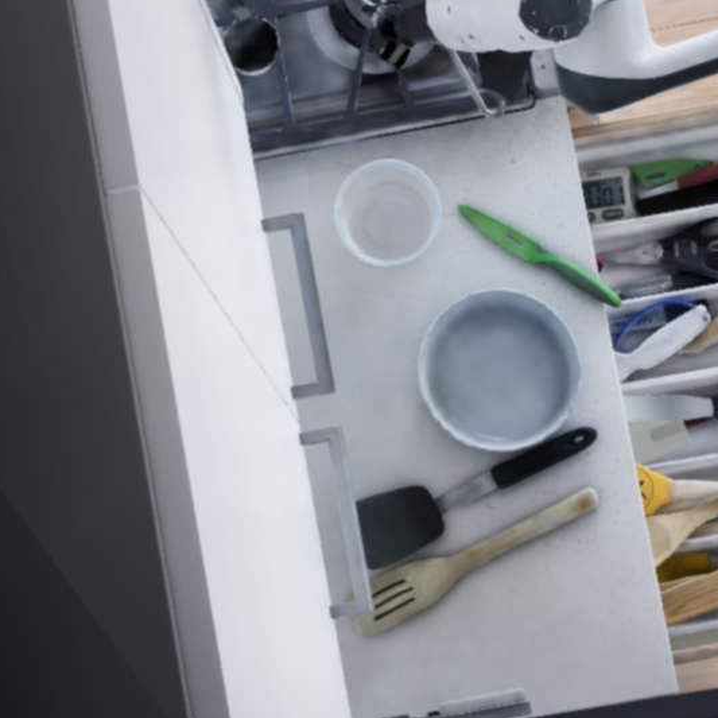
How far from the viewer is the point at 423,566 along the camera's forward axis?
9.601ft

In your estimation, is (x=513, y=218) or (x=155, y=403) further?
(x=513, y=218)

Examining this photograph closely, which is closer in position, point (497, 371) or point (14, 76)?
point (14, 76)

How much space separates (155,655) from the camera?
1367 mm

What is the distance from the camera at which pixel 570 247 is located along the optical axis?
297.7 centimetres

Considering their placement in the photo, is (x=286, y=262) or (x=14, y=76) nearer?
(x=14, y=76)

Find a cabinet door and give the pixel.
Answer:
(286,635)

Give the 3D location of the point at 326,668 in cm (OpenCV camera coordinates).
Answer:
(-2.7, 25.4, 220.5)

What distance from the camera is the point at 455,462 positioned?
295.1 centimetres

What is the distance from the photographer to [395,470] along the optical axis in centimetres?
295.4

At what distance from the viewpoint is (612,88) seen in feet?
8.540

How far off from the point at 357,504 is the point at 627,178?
0.533 metres

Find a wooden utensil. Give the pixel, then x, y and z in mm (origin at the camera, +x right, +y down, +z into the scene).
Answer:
(411, 592), at (57, 254, 2925)

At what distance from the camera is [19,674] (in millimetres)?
1370

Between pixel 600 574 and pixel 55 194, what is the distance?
1.612 meters

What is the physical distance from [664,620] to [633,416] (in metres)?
0.261

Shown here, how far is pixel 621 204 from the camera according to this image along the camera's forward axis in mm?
3120

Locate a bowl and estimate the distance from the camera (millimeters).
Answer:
[516,373], 2953 millimeters

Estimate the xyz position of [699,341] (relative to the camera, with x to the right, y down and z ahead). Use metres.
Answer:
(0.391, -0.020, 3.081)

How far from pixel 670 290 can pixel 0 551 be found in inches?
71.74
